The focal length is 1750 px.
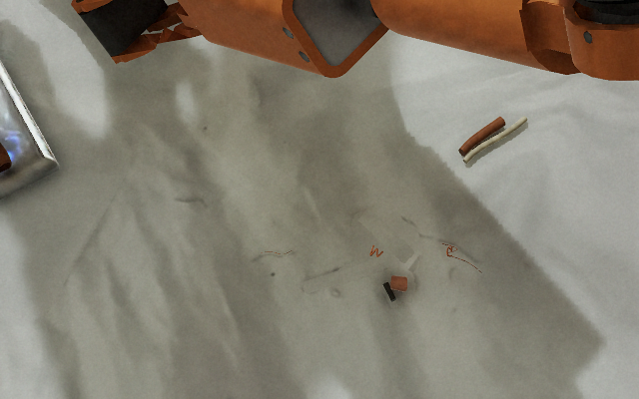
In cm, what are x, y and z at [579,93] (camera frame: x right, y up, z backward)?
(11.3, 4.6, -75.9)

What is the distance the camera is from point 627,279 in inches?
28.58

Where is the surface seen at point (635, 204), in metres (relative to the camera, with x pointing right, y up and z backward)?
(0.133, -0.002, -0.739)

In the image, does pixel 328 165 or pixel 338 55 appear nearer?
pixel 338 55

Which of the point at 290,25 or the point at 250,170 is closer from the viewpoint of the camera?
the point at 290,25

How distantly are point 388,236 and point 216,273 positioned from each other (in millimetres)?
74

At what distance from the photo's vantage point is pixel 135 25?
2.294 feet

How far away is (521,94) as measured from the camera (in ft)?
2.49

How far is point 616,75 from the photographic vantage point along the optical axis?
0.49m

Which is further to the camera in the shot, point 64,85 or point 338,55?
point 64,85

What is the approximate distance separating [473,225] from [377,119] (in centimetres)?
6.4

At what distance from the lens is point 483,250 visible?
73.2 cm

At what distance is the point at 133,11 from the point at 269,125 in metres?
0.09

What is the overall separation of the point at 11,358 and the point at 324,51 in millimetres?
205

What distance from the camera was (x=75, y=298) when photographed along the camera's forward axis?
727 millimetres

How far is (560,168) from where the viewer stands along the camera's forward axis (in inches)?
29.36

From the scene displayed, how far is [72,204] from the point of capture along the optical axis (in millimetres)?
743
